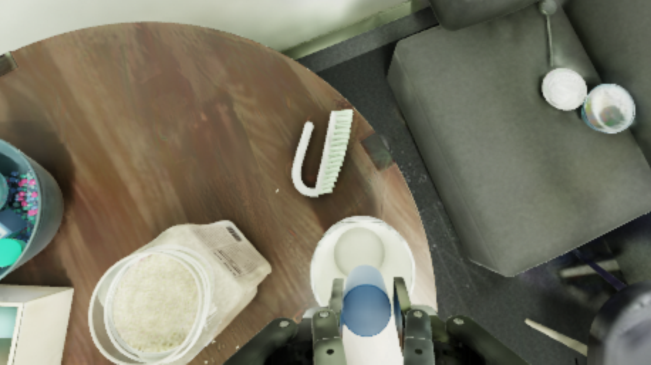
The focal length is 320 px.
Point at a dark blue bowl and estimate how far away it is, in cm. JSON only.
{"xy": [47, 223], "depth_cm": 35.7}
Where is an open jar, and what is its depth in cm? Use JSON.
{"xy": [127, 311], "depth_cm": 27.3}
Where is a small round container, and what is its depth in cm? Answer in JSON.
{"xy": [614, 102], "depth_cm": 116.2}
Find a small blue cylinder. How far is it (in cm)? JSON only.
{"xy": [360, 297], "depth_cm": 18.7}
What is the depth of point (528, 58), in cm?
120.8
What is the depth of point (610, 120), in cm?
116.9
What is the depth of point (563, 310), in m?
1.444
